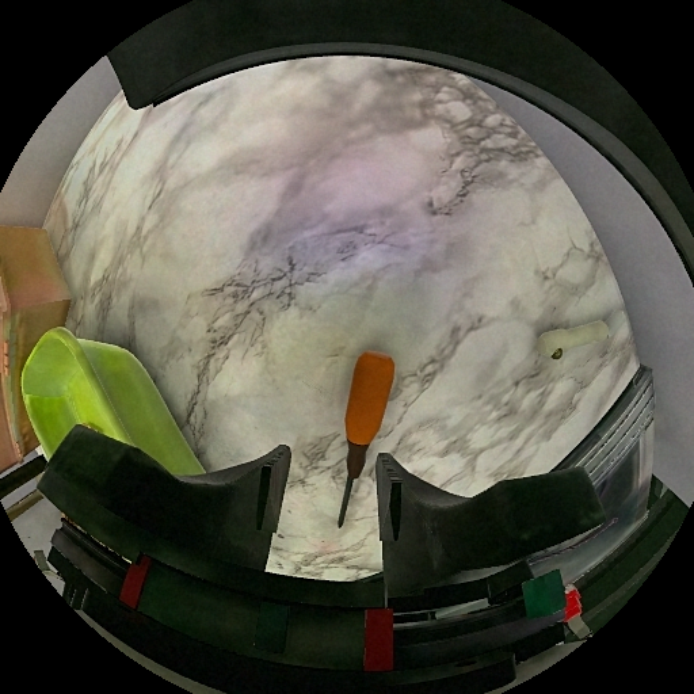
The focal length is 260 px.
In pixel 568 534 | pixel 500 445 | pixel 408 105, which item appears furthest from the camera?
pixel 500 445

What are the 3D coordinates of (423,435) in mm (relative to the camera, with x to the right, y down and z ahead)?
(63, 73, 200)

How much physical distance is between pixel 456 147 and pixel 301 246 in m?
0.142

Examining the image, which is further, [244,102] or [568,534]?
[244,102]

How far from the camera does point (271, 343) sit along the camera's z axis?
189mm

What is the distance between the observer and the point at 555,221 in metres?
0.151

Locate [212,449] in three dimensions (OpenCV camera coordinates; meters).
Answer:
(-0.131, 0.099, 0.217)

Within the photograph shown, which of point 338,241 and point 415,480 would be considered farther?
point 338,241

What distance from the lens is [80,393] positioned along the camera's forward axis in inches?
8.64

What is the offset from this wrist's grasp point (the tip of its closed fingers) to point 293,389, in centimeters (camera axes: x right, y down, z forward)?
(-3.4, -2.0, 6.4)

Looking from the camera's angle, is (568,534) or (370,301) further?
(370,301)

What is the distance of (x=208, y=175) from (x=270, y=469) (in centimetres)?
21.6

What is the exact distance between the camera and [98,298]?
18.9 centimetres

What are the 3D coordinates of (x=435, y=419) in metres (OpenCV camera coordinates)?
(0.071, 0.058, 0.196)

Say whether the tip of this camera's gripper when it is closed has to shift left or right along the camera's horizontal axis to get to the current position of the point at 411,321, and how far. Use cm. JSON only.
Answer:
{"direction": "right", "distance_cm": 5.2}

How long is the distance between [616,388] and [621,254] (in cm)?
14.7

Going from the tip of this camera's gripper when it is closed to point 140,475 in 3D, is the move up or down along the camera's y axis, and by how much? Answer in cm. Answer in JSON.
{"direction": "up", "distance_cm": 3.3}

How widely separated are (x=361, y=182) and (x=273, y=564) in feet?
1.460

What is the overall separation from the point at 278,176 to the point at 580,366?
0.308 metres

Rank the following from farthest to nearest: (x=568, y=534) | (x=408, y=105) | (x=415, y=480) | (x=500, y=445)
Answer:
(x=500, y=445), (x=408, y=105), (x=415, y=480), (x=568, y=534)

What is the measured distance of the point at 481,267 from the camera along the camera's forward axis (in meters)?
0.167

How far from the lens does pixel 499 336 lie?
17.7cm

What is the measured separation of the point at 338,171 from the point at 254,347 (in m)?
0.145

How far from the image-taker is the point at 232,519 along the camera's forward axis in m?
0.063

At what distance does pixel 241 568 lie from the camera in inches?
0.74

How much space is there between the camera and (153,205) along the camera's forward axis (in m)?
0.166

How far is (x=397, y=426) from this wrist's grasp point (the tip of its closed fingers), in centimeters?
8.2
